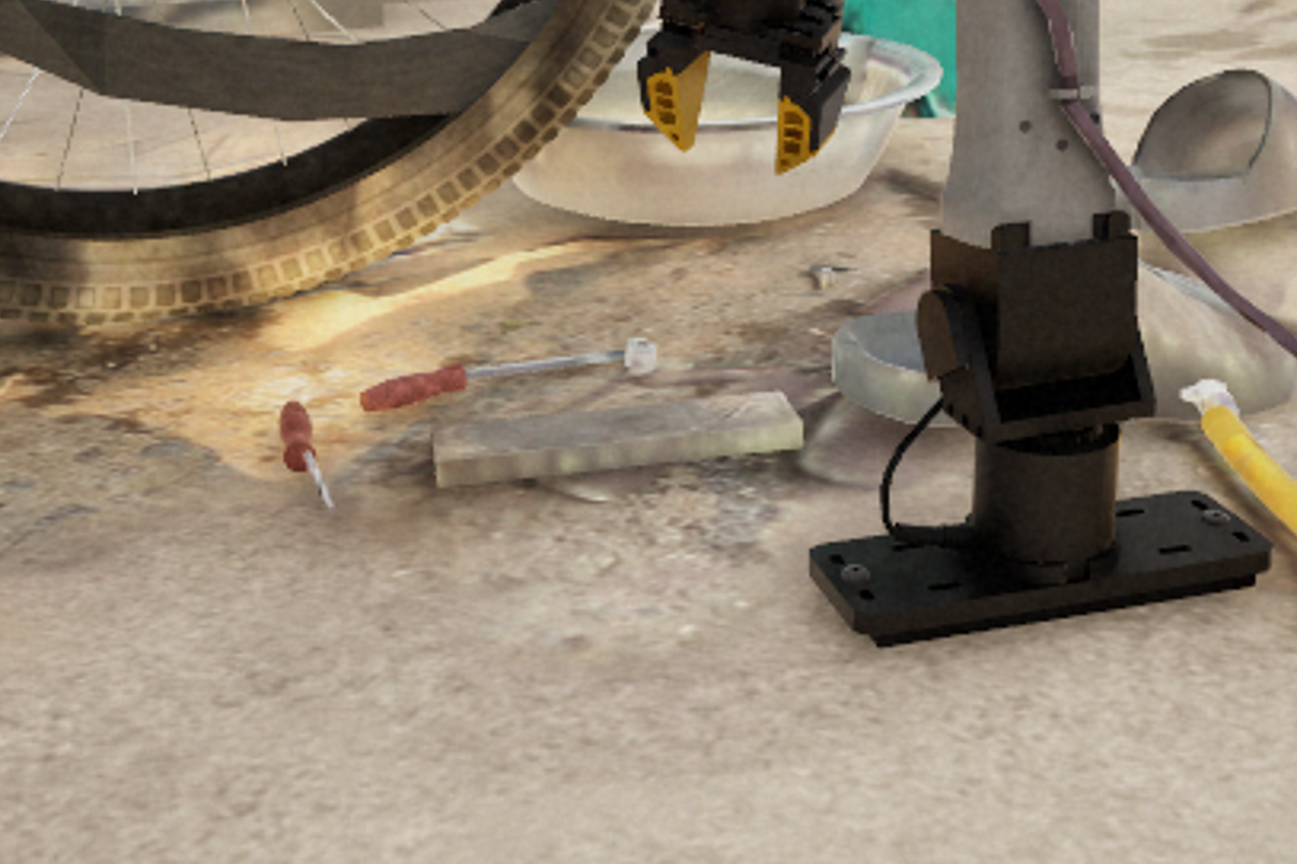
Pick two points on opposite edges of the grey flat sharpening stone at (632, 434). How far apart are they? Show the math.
Real size ~ 19.3 cm
Edge pixels: (433, 456), (799, 416)
Apparent size = sqrt((799 - 433)**2 + (456 - 416)**2) = 368 px
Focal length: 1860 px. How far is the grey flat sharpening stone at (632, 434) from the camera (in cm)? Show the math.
Depth = focal length * real size / apparent size = 1860 * 19.3 / 368 = 97.5 cm
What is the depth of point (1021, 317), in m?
0.769
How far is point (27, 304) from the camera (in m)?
1.149
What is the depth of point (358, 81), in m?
1.172
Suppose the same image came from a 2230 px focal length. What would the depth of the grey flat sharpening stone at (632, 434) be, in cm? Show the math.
Depth = focal length * real size / apparent size = 2230 * 19.3 / 368 = 117.0 cm
